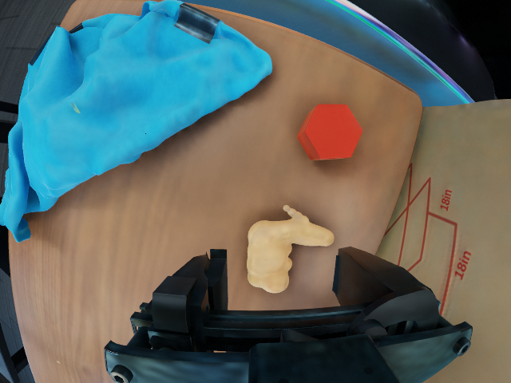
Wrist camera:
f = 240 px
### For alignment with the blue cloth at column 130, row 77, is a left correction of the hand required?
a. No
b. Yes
b

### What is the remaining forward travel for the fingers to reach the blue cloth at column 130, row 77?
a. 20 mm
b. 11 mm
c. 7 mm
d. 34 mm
d

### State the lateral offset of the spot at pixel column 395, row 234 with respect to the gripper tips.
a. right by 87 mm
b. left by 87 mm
a

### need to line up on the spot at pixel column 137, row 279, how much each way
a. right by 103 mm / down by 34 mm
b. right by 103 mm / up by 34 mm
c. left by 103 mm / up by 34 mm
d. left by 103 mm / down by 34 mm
d

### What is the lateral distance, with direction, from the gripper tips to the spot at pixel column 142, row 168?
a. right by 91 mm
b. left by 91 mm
b

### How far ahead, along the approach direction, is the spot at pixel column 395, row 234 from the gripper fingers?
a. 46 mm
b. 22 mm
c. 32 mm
a

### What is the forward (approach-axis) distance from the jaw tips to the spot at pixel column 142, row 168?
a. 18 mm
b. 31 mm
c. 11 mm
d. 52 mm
d

